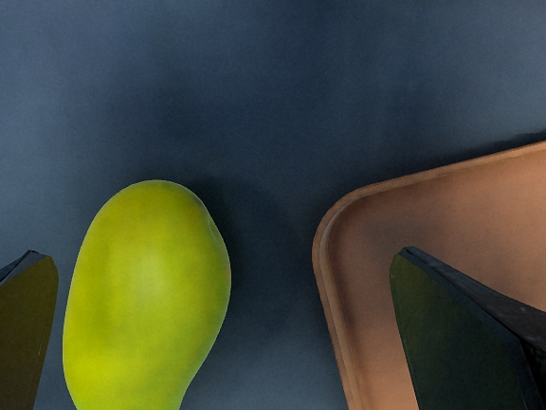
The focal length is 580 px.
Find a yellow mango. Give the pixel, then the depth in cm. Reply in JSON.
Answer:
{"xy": [144, 341], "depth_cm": 20.9}

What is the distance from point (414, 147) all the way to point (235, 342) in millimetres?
117

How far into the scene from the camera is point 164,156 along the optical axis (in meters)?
0.247

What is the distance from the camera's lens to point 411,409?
10.27 inches

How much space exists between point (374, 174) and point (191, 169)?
0.251 ft

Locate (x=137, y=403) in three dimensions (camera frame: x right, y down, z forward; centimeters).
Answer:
(-5.2, 7.7, 22.3)

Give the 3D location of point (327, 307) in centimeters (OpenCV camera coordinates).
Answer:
(2.2, 4.2, 24.0)

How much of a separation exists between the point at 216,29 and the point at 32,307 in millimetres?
143

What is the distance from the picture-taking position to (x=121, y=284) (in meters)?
0.203

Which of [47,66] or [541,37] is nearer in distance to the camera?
[541,37]

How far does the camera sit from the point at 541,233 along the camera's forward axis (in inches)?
9.29

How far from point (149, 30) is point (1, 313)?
0.155 metres

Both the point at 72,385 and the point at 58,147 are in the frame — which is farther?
the point at 58,147

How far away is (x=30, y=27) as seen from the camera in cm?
24.0

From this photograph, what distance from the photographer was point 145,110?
0.799 ft

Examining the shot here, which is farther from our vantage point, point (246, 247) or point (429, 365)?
point (246, 247)

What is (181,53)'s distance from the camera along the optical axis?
0.236 m

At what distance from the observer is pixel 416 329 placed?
0.434ft
